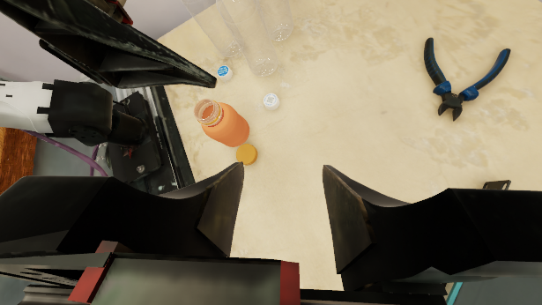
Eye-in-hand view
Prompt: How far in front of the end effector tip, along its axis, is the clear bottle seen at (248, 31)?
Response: 9.1in

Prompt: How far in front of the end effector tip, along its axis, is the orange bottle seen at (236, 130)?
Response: 5.7in

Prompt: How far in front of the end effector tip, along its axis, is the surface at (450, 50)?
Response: 10.7in

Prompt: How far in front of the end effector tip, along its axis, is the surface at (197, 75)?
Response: 1.8in

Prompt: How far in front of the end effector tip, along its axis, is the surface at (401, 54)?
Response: 11.1in

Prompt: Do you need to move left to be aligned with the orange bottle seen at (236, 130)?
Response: yes

